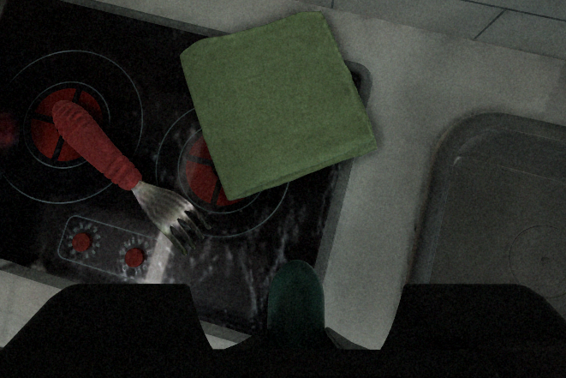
Prompt: In the wrist-mounted camera's picture, how far above or below the tool's aim does the red handled fork near column 102, row 157 appear?
Response: up by 5.7 centimeters

Prompt: Current distance from fingertips to the light green cloth near column 261, row 100?
Response: 13.6 centimeters

Prompt: tcp to the red handled fork near column 102, row 157 along the approach axis, how far
Response: 7.7 centimeters

Prompt: how far is the red handled fork near column 102, row 157 off the gripper centerline, left or right?
Response: left by 12.1 centimeters

